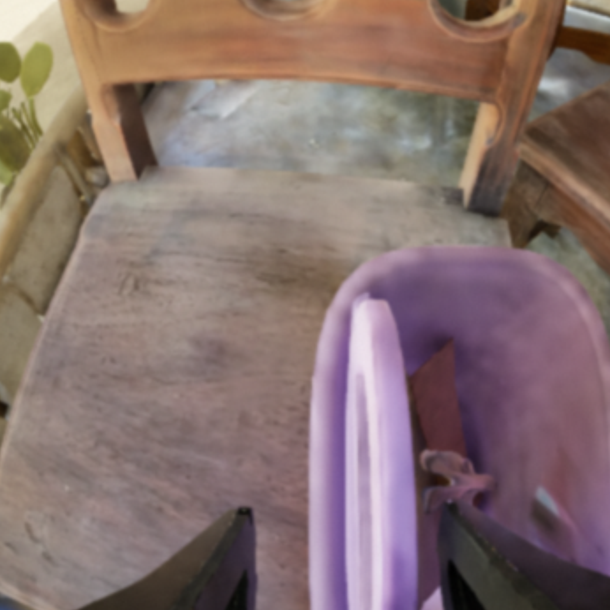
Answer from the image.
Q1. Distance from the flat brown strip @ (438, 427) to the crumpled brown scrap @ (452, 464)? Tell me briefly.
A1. Looks like 1.2 inches.

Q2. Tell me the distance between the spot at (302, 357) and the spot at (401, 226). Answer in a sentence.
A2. I'd say 5.9 inches.

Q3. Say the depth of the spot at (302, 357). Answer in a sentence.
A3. That's 13.0 inches.

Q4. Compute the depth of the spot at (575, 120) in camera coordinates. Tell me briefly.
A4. Maybe 18.1 inches.

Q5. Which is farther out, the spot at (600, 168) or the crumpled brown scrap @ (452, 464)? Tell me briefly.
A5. The spot at (600, 168), I'd say.

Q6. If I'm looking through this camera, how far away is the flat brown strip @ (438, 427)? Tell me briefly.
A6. About 9.2 inches.

